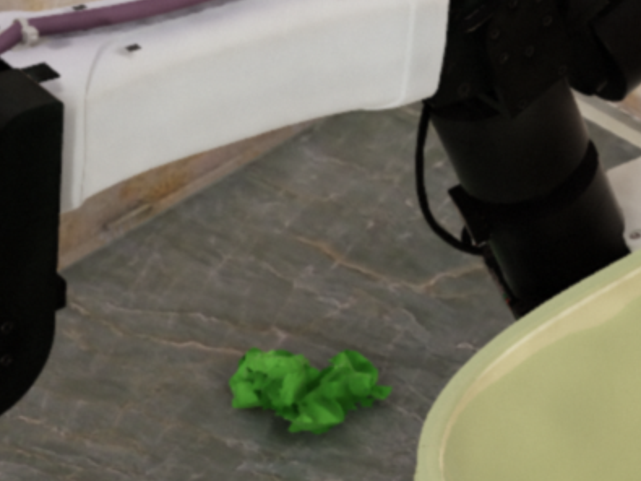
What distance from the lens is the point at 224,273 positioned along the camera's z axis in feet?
4.67

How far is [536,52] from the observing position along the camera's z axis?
107.0 cm

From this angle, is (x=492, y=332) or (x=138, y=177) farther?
(x=138, y=177)

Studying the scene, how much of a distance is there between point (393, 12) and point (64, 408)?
1.298 ft

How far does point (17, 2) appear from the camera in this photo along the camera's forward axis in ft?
4.66

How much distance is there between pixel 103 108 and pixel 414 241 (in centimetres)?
49.9

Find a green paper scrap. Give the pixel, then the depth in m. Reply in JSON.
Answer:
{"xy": [263, 382], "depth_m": 1.324}

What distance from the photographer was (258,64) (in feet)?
3.27

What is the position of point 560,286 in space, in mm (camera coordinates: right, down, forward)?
(100, 19, 1166)

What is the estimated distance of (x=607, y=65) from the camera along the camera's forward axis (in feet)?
3.71

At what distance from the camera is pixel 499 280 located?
1198 millimetres

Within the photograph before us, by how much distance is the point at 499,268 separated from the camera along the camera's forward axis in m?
1.20

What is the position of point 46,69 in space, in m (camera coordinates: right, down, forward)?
(-0.092, -0.058, 0.942)

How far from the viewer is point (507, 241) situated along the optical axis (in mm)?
1155

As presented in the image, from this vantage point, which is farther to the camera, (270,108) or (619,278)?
(270,108)

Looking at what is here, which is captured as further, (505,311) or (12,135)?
(505,311)

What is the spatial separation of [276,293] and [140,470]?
142 mm

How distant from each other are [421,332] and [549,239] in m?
0.24
